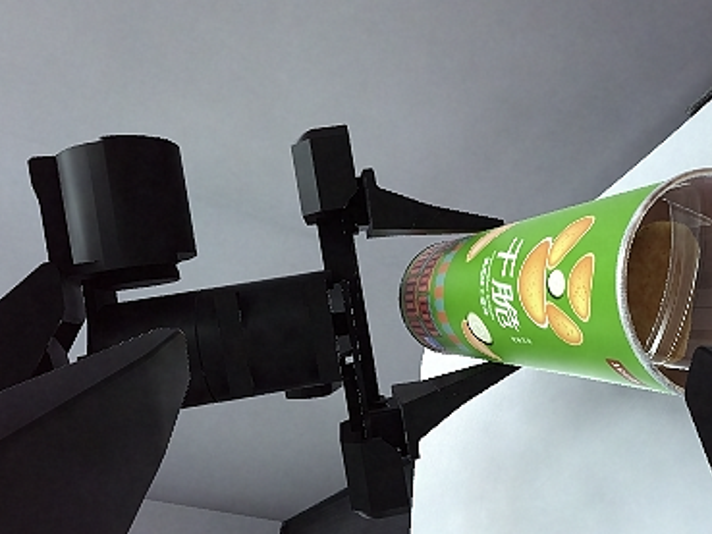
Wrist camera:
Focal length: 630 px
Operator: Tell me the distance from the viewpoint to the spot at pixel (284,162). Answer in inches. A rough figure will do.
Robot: 38 inches
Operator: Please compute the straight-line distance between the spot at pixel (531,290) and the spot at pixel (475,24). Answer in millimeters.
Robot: 584 millimeters
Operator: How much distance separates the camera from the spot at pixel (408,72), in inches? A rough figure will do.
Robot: 31 inches
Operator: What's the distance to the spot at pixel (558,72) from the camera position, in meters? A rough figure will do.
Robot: 0.76 meters
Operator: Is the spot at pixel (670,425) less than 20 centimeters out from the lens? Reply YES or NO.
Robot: NO
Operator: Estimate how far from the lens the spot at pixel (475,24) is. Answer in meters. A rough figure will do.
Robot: 0.72 meters
